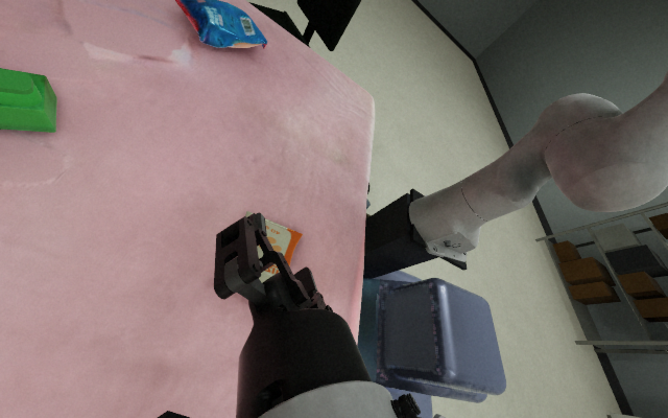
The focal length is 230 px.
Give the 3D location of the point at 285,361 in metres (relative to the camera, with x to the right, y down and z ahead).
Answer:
(-0.024, 0.076, 0.115)

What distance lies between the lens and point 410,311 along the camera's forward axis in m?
0.546

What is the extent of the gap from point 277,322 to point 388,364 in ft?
1.725

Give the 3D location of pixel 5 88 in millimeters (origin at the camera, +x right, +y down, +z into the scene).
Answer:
(-340, -125, 241)

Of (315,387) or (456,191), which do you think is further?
(456,191)

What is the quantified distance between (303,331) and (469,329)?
522mm

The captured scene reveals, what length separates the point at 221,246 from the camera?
0.527 feet

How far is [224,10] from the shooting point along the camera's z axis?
0.486 m

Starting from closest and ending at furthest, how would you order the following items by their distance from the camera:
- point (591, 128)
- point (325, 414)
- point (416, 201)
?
1. point (325, 414)
2. point (591, 128)
3. point (416, 201)

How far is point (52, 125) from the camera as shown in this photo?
28.8 cm

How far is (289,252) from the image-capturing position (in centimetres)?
36.9

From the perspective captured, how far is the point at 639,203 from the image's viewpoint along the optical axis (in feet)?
1.032

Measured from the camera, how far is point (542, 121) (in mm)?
436

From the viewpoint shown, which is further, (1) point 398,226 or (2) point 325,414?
(1) point 398,226

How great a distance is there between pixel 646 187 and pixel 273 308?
0.474 meters

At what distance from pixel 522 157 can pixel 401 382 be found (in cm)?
54.3

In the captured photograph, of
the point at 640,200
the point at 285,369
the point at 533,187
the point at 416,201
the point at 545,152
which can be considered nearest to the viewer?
the point at 285,369

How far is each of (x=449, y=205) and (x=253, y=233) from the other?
0.488 meters

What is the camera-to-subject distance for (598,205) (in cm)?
33.4

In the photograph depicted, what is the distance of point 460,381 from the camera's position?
0.437 metres

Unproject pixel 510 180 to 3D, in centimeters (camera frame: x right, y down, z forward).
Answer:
(33.9, -5.5, 44.5)

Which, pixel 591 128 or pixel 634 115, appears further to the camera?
pixel 591 128

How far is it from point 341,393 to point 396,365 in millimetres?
522
